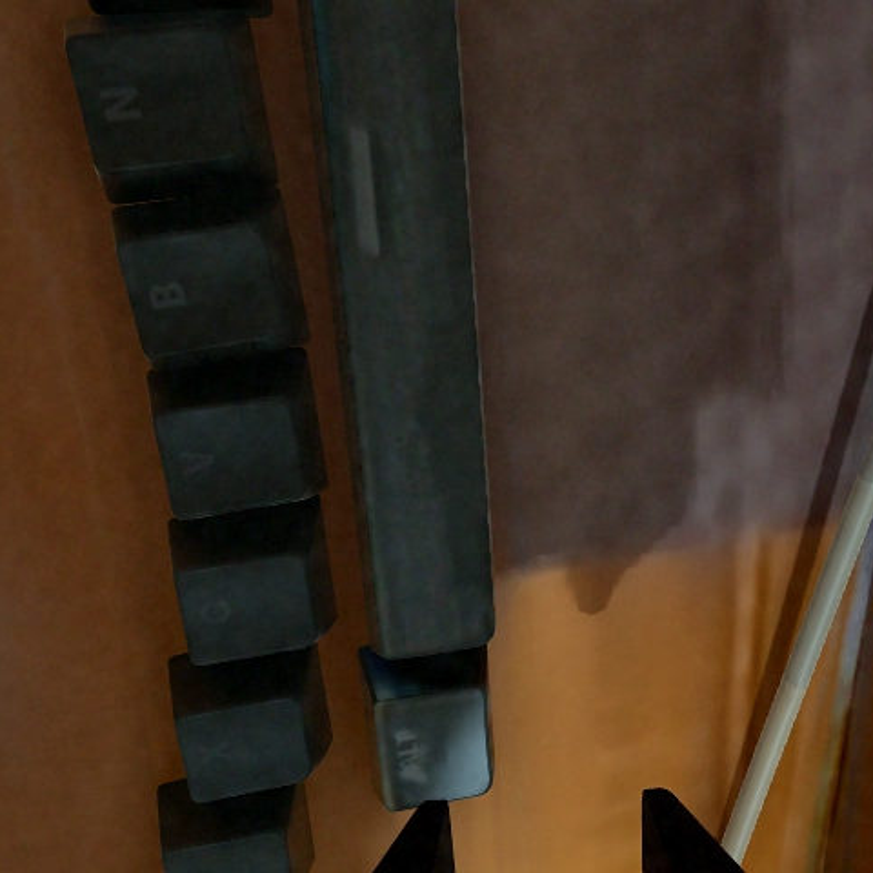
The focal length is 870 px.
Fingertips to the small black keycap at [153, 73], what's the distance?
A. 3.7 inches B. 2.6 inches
A
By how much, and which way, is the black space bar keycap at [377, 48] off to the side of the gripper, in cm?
left: 1.8 centimeters
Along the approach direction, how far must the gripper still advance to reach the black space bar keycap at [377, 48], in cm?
1.8 centimeters
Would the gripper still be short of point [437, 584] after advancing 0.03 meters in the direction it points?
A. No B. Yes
A
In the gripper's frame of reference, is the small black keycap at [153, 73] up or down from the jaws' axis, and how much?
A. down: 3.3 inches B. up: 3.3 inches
B
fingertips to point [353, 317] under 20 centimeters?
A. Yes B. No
A
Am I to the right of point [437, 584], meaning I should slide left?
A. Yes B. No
A
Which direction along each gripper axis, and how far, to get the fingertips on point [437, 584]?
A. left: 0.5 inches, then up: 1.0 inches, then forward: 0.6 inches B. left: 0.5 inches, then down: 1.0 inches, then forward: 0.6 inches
A
